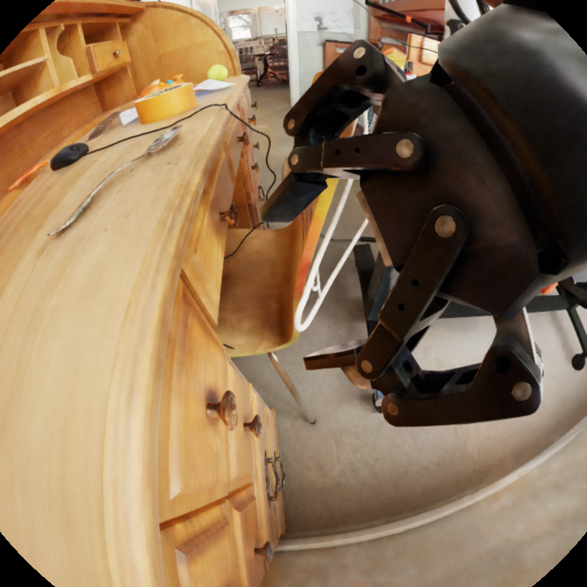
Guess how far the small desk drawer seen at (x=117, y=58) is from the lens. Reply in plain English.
38.7 centimeters from the camera.
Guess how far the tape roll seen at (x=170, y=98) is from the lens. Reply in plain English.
32.5 centimeters from the camera.
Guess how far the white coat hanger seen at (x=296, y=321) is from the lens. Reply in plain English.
26.2 centimeters from the camera.
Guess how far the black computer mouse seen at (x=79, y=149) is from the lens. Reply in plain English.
29.8 centimeters from the camera.
